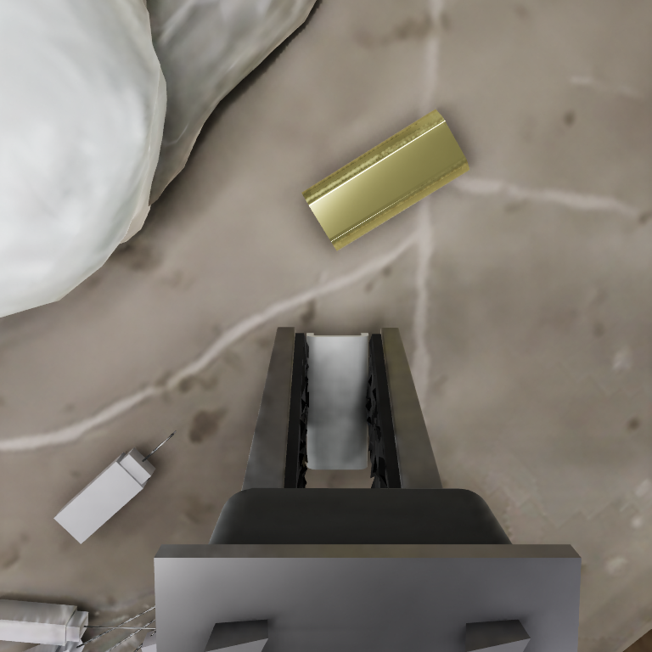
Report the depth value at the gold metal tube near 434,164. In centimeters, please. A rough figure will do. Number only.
16
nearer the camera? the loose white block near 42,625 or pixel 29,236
pixel 29,236
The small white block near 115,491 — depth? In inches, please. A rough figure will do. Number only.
7
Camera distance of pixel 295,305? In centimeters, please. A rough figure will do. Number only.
18
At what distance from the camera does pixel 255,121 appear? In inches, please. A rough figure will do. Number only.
7
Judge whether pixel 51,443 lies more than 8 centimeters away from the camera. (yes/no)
yes
